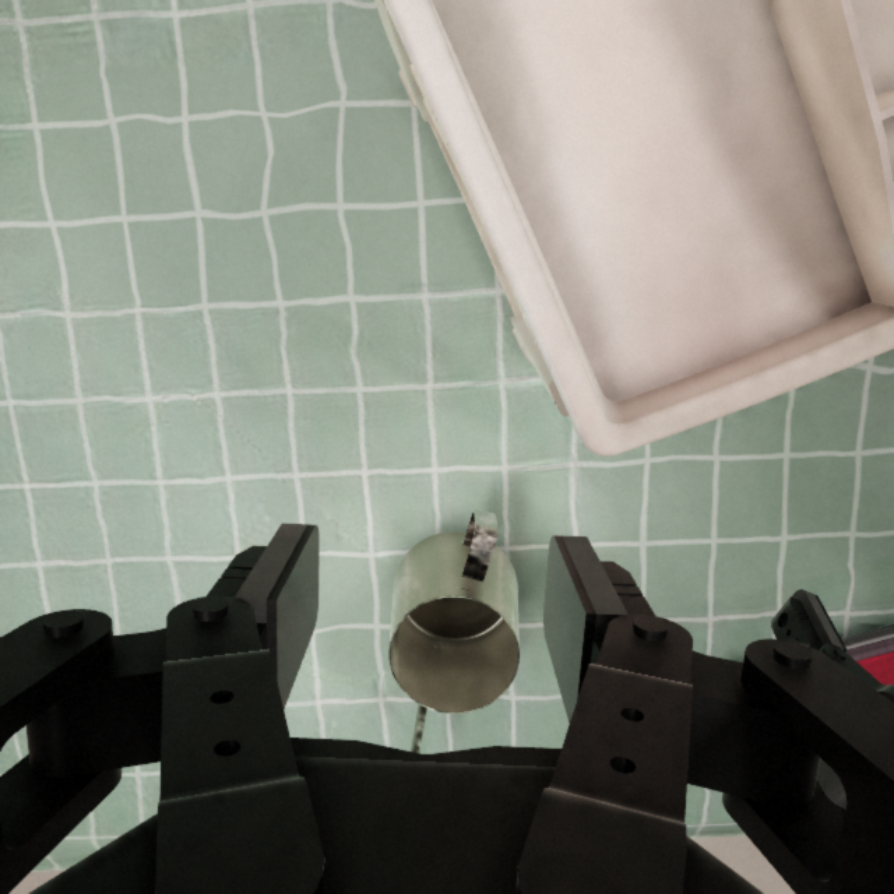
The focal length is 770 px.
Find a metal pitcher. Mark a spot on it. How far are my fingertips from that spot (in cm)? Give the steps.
Where the fingertips would meet: at (432, 583), depth ≈ 15.3 cm
Metal pitcher: at (461, 613), depth ≈ 45.1 cm
Forward = object depth - fingertip depth = 45.1 - 15.3 = 29.8 cm
Right of the fingertips ≈ 1.1 cm
Down from the fingertips ≈ 7.0 cm
Total distance = √(forward² + right² + down²) = √(29.8² + 1.1² + 7.0²) = 30.6 cm
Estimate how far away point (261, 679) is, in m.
0.086
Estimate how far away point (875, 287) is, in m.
0.213
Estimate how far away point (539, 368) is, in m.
0.256
